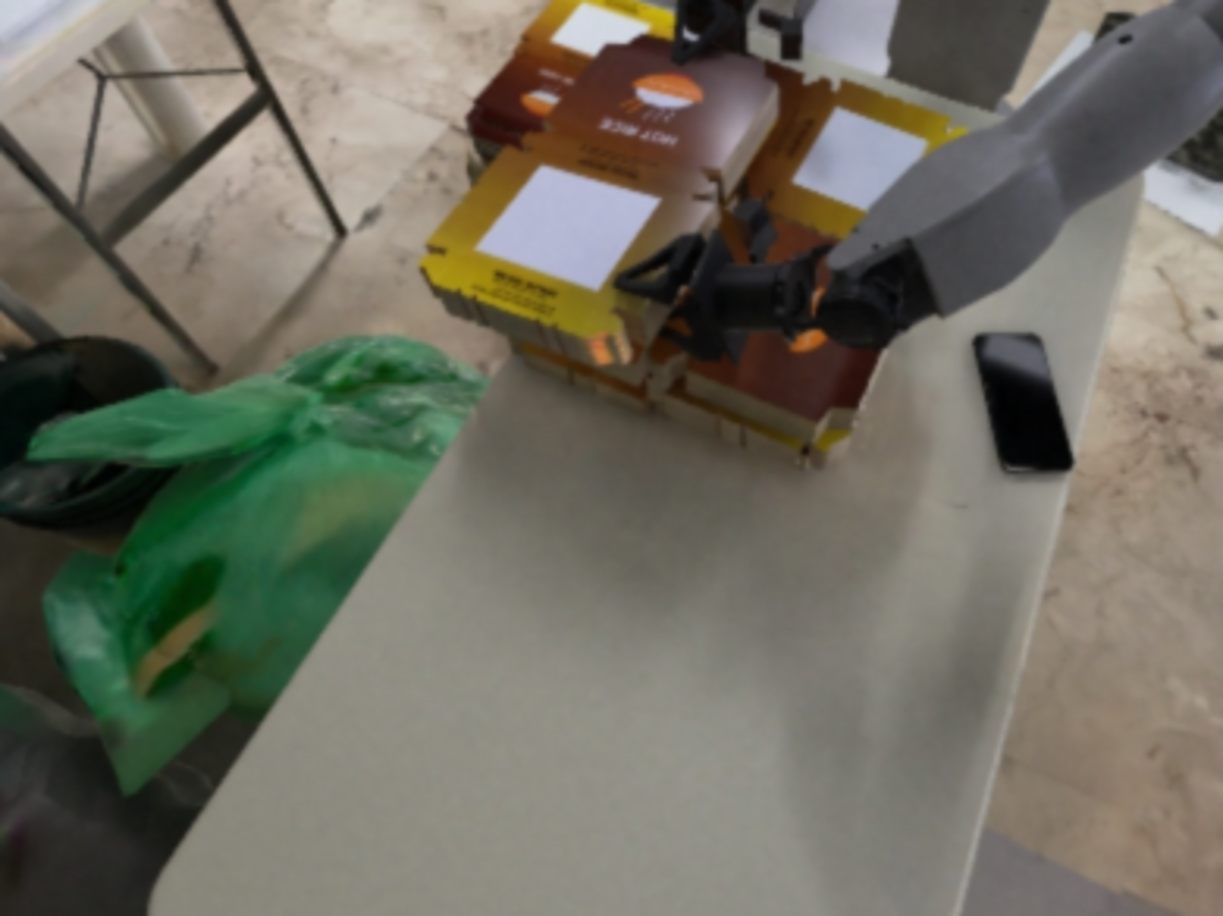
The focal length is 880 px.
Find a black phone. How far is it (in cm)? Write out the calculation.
Position in the image: (1020, 440)
Opposite edges: (988, 411), (1056, 394)
Apparent size = √((1056 - 988)² + (411 - 394)²) = 70 px
Real size ≈ 8.0 cm
Depth = focal length × real size / apparent size = 880 × 8.0 / 70 = 100.6 cm
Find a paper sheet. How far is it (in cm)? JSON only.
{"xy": [1212, 218], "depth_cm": 211.6}
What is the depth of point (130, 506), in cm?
134.0
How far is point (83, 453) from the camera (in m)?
1.095
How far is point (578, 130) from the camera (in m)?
0.893
